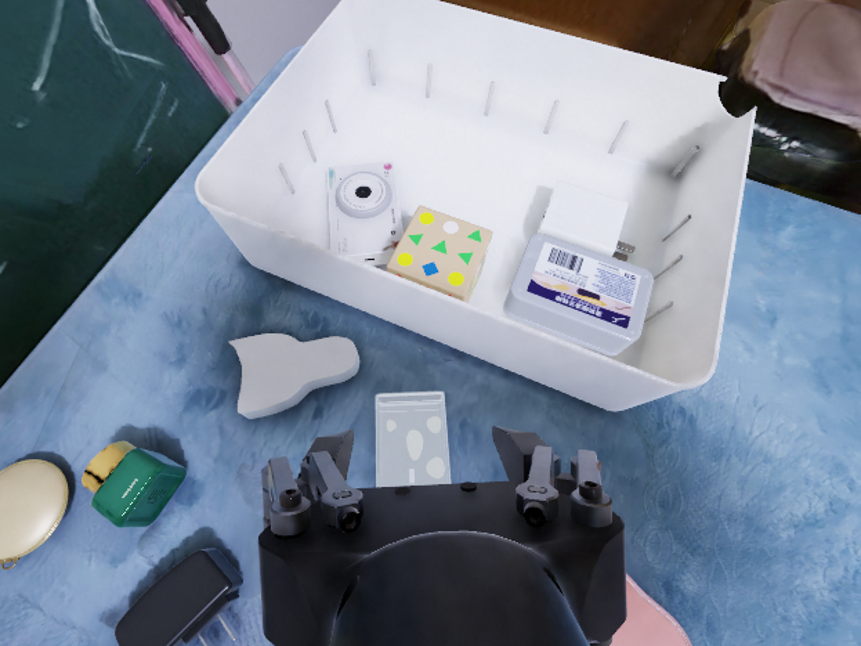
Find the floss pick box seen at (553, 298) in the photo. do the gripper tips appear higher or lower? Lower.
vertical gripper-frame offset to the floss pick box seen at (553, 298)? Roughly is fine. 0.07 meters up.
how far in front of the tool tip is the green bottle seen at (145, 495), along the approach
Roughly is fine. ~0.03 meters.
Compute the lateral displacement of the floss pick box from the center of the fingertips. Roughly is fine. 0.09 meters to the right.
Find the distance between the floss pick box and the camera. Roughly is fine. ~0.31 meters.
